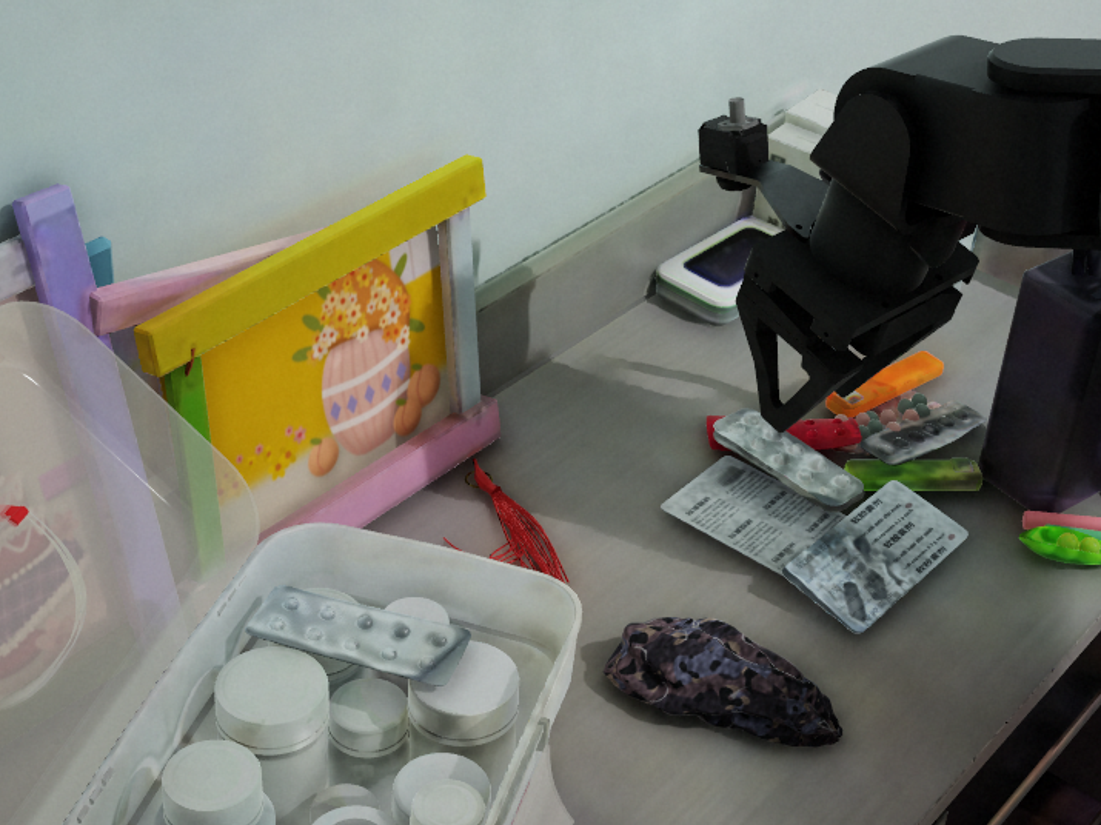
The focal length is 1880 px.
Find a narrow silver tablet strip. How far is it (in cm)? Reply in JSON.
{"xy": [404, 636], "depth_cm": 73.6}
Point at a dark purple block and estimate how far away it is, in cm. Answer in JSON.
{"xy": [1054, 359], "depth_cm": 92.3}
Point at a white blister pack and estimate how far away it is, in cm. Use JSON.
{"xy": [827, 485], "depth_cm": 94.9}
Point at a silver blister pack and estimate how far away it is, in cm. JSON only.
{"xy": [747, 507], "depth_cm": 94.3}
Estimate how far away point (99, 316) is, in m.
0.756
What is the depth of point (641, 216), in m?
1.060
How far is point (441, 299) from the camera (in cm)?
93.3
